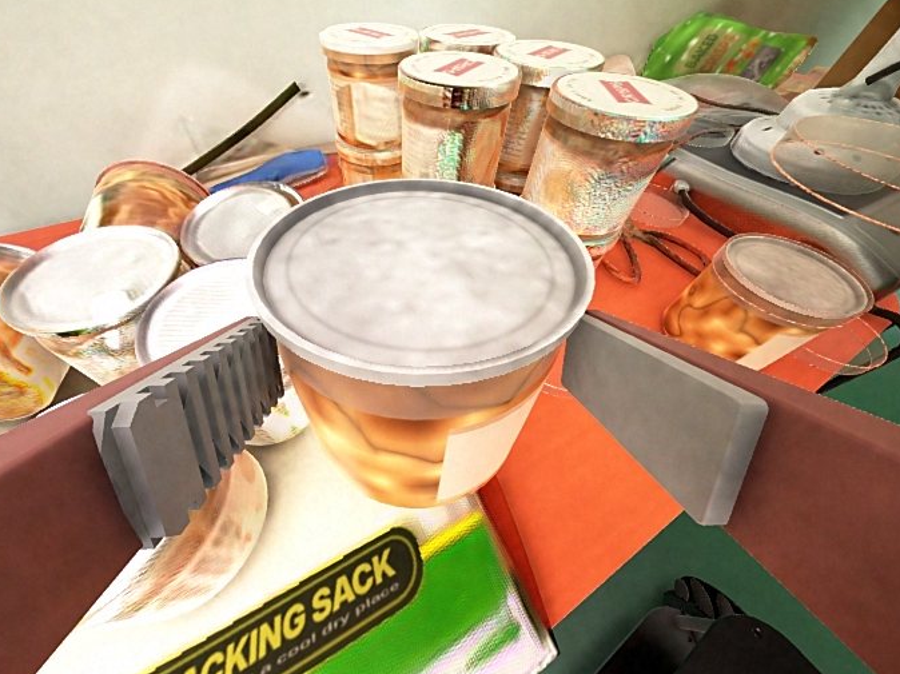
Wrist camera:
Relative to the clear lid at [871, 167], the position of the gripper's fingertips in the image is lower.
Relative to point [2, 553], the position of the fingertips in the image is higher.
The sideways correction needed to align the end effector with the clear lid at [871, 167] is 0.176 metres to the right.
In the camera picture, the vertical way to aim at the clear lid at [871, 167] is up.
